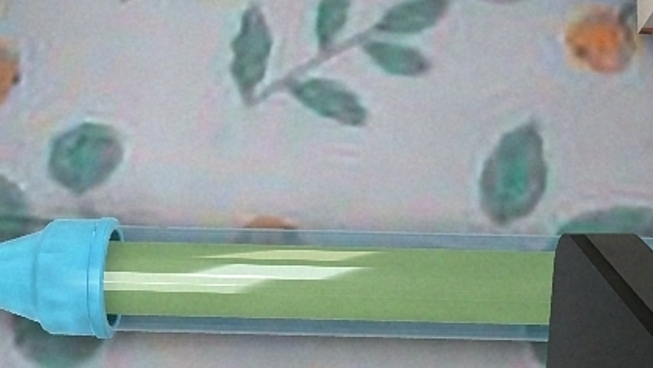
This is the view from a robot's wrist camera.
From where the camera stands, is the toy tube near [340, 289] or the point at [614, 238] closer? point at [614, 238]
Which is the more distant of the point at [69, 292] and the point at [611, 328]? point at [69, 292]
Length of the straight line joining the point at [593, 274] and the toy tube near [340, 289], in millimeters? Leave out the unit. 177
